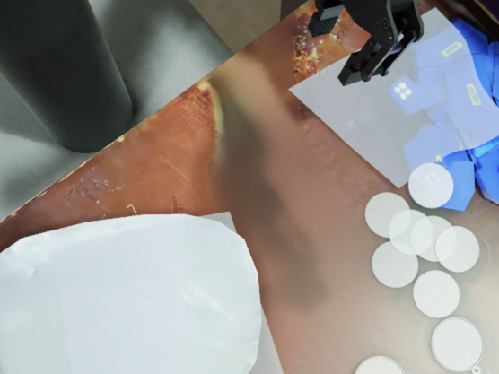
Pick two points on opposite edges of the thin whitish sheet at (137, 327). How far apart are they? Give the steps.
Actual size ≈ 8.4 cm
Endpoints: (64, 329), (186, 327)
Size in the image = sqrt((186 - 64)^2 + (329 - 327)^2) = 122 px
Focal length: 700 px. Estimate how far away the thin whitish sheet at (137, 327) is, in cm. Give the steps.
Depth = focal length * actual size / size in the image = 700 * 8.4 / 122 = 48.2 cm
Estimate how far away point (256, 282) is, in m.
0.522
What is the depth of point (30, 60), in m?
0.752
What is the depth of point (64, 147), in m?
1.041
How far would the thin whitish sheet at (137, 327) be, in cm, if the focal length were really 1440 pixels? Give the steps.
Depth = focal length * actual size / size in the image = 1440 * 8.4 / 122 = 99.1 cm
